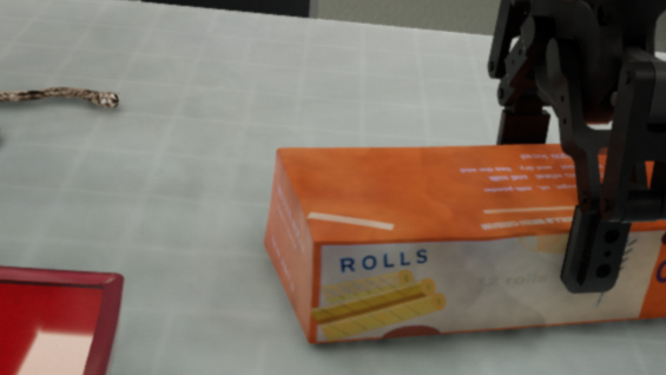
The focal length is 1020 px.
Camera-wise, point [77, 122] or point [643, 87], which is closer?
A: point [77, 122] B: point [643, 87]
B
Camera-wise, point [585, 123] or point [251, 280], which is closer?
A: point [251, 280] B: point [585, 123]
B
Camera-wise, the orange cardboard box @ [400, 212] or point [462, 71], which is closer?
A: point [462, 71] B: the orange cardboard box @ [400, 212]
B
